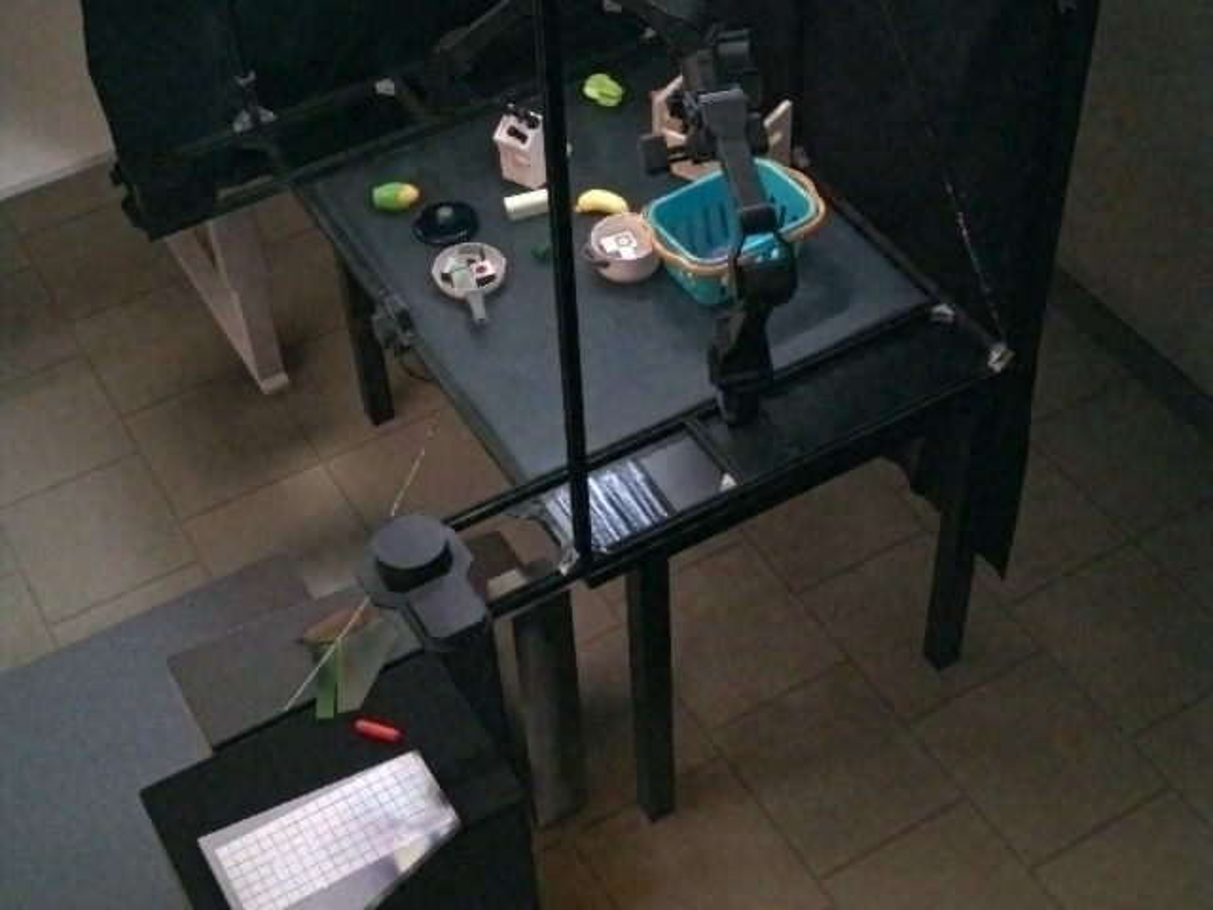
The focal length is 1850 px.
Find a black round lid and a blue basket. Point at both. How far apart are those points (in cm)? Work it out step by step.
Black round lid: at (450, 226), depth ≈ 309.4 cm
Blue basket: at (656, 224), depth ≈ 290.3 cm
Difference across the image ≈ 34.1 cm
Depth difference = 309.4 − 290.3 = 19.1 cm
Distance = √(difference across the image² + depth difference²) = √(34.1² + 19.1²) = 39.1 cm
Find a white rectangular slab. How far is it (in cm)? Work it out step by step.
Location: (270, 854)
Edges: (225, 898), (450, 806)
Span in the image = √((450 − 225)² + (898 − 806)²) = 243 px
Physical span ≈ 33.1 cm
Distance from the camera = focal length × physical span / span in the image = 1850 × 33.1 / 243 = 252.0 cm
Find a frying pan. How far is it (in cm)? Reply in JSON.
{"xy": [467, 294], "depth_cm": 295.8}
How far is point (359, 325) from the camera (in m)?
3.655
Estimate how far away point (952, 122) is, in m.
2.730
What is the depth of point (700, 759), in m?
3.274
